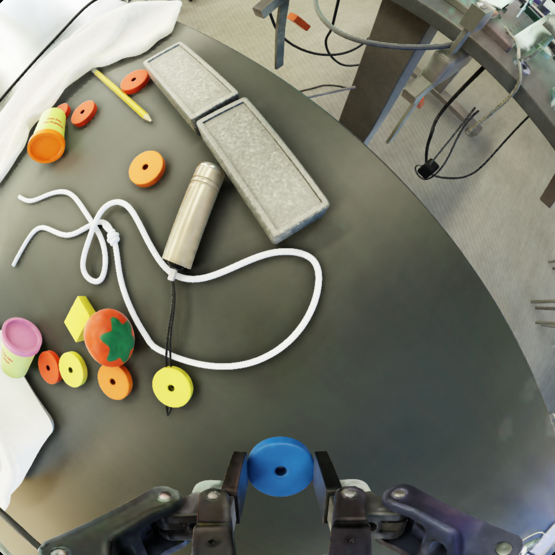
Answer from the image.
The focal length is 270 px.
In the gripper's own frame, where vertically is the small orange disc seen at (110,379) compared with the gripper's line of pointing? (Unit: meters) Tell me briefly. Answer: Shift 0.018 metres up to line up.
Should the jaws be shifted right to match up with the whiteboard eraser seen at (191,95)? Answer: No.
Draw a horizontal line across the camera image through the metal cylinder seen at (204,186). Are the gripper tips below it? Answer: Yes.
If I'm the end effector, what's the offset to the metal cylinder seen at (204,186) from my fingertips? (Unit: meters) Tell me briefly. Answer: It needs 0.058 metres left, 0.179 metres up and 0.054 metres forward.
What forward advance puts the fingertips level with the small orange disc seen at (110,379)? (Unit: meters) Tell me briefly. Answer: Still 0.078 metres.
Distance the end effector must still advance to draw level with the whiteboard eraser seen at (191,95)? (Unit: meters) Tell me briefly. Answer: Around 0.045 metres forward.
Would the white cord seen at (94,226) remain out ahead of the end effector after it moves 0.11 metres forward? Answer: No.
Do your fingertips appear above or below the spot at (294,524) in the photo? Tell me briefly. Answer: In the photo, the fingertips are above the spot at (294,524).
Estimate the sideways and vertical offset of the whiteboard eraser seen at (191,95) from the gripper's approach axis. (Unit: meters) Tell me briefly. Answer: It's 0.080 metres left and 0.274 metres up.
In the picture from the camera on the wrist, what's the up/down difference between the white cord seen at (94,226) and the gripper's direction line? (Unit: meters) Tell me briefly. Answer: That's 0.156 metres up, gripper frame.
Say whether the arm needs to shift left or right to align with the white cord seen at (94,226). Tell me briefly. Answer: Left!
